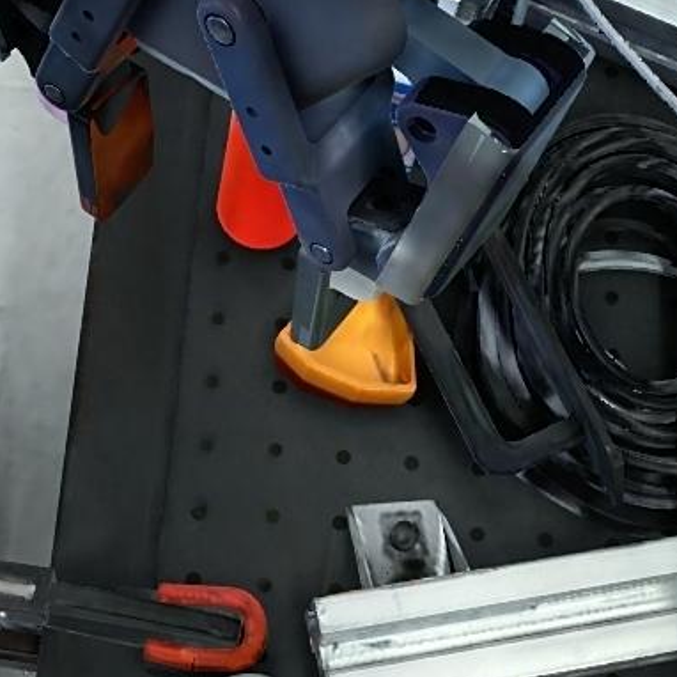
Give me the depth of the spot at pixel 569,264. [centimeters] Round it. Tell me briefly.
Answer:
Somewhere near 55 centimetres.
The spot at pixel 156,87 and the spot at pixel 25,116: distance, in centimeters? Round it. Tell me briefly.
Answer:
The distance is about 81 centimetres.
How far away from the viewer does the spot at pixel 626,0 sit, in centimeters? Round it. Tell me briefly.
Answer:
Looks like 58 centimetres.
